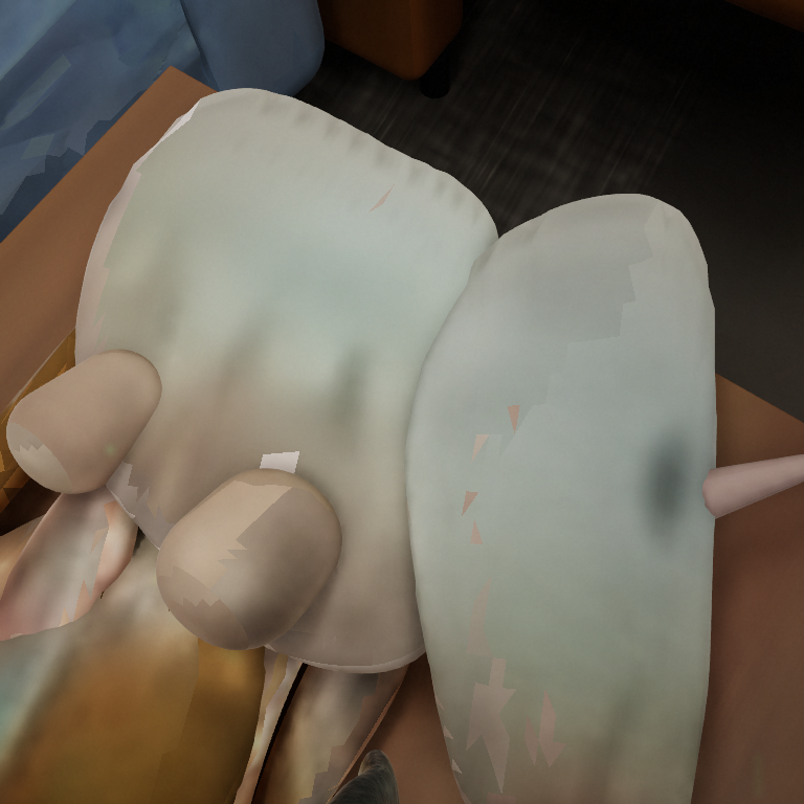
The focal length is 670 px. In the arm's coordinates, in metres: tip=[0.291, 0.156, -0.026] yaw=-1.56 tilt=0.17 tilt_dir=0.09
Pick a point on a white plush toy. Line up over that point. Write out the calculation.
White plush toy: pixel (263, 357)
Where the gripper would land: (601, 780)
Error right in the picture ≈ -0.084 m
Error up in the picture ≈ 0.107 m
Picture right, in the arm's axes = (cos(yaw), sin(yaw)) = (cos(-1.56), sin(-1.56)) = (0.011, -1.000)
Picture up, in the arm's axes = (-sin(yaw), cos(yaw)) = (1.000, 0.011)
Move = error right × picture right + error up × picture up = -0.084 × (0.011, -1.000) + 0.107 × (1.000, 0.011) = (0.106, 0.085) m
New position = tip + move = (0.291, 0.156) + (0.106, 0.085) = (0.397, 0.241) m
Distance to move = √(0.106² + 0.085²) = 0.136 m
Lined up to begin with (within 0.02 m)? 0.136 ≥ 0.02, so no
